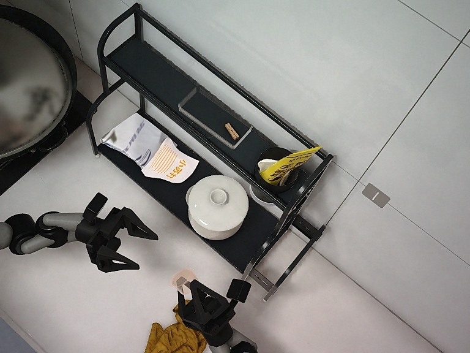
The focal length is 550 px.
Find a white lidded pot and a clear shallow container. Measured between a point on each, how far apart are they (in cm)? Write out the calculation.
White lidded pot: pixel (224, 198), depth ≈ 124.5 cm
Clear shallow container: pixel (199, 108), depth ≈ 110.7 cm
Difference in the image plane ≈ 19.2 cm
Depth difference = 124.5 - 110.7 = 13.8 cm
Distance = √(difference in the image plane² + depth difference²) = √(19.2² + 13.8²) = 23.6 cm
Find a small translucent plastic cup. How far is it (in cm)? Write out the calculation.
Pixel: (180, 282)
Edges: (176, 289), (192, 268)
Apparent size = √((192 - 176)² + (289 - 268)²) = 26 px
True size ≈ 4.8 cm
Distance = focal length × true size / apparent size = 550 × 4.8 / 26 = 101.5 cm
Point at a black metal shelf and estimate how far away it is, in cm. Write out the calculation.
Pixel: (262, 233)
Edges: (99, 65), (314, 242)
Apparent size = √((314 - 99)² + (242 - 65)²) = 278 px
True size ≈ 63.3 cm
Distance = focal length × true size / apparent size = 550 × 63.3 / 278 = 125.2 cm
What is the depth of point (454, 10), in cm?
63.9
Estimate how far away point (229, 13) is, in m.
0.933
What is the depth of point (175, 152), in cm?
138.4
